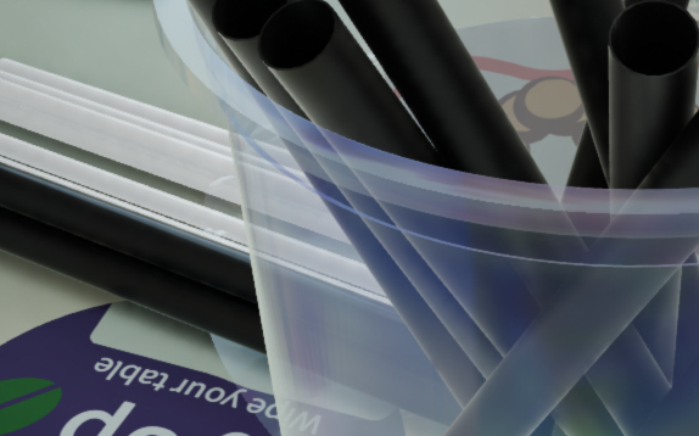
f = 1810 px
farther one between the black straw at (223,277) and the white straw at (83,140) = The white straw.
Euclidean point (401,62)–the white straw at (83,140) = 29.5 centimeters.
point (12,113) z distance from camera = 54.1 centimeters.
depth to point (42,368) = 45.3 centimeters.
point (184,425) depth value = 43.3 centimeters.
